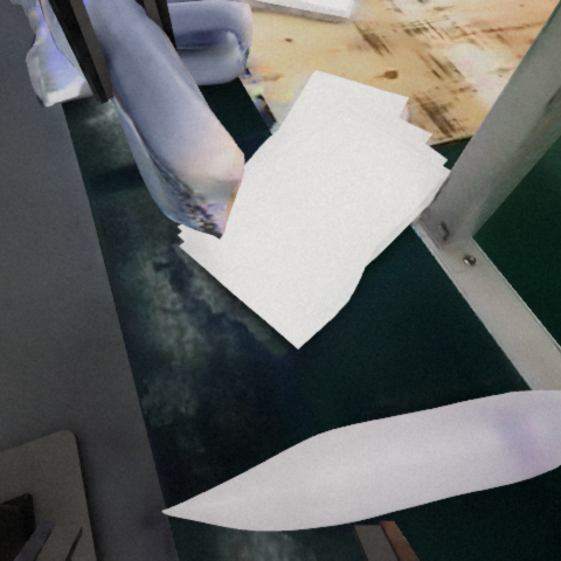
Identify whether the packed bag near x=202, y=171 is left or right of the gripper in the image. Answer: Pretty sure it's left.
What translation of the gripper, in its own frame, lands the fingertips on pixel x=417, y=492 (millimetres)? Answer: You'd move 98 millimetres right, 39 millimetres down and 70 millimetres forward.
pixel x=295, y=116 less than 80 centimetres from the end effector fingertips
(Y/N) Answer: Y
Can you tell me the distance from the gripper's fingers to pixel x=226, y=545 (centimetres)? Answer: Around 16.9 centimetres, I'd say.
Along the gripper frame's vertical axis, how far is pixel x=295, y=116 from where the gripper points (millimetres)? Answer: For the arm to point straight at pixel x=295, y=116, its up/down shift in the gripper frame is 217 millimetres up.
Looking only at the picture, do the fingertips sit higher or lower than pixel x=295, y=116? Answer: In the picture, the fingertips appear lower than pixel x=295, y=116.
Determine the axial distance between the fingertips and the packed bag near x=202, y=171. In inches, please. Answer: About 4.1 inches along the axis.
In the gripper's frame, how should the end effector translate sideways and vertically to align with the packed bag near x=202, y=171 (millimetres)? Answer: Shift 10 millimetres left and 122 millimetres up.
